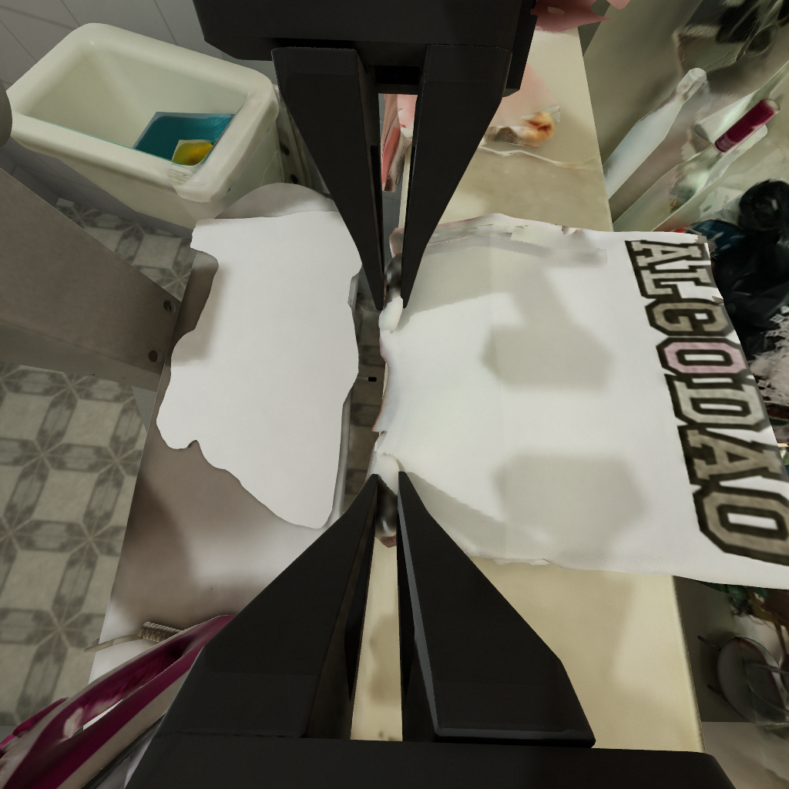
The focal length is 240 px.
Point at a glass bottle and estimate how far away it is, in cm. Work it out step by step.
Position in the image: (685, 184)
Endpoints: (659, 178), (683, 205)
Span in the image = sqrt((683 - 659)**2 + (205 - 178)**2) = 36 px
True span ~ 8.0 cm
Distance = focal length * true span / span in the image = 240 * 8.0 / 36 = 53.3 cm
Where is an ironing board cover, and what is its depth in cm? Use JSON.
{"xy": [175, 573], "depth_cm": 39.0}
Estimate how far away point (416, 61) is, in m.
0.062
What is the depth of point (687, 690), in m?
0.115
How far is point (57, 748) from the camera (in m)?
0.208
